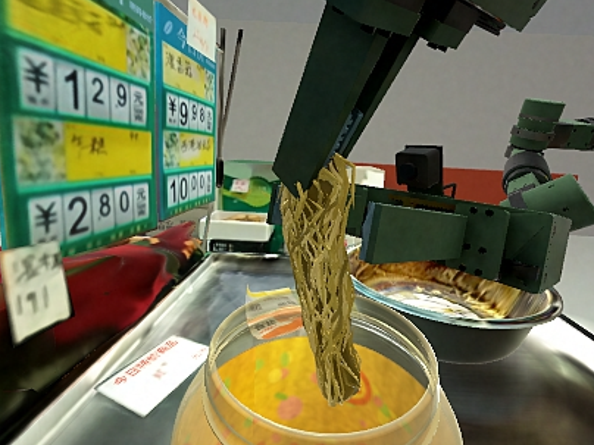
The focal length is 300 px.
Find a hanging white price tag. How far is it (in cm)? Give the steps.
Position in the image: (28, 294)
Opposite edges: (27, 245), (44, 331)
Span in the image = √((44 - 27)² + (331 - 245)²) = 88 px
Real span ≈ 8.6 cm
Distance = focal length × real span / span in the image = 300 × 8.6 / 88 = 29.3 cm
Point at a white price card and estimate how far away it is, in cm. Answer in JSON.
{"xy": [146, 381], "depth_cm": 41.3}
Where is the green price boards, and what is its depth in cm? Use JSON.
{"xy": [99, 96], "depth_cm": 36.2}
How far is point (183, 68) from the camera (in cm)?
54.0
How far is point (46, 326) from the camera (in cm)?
29.2
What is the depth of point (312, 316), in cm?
15.0
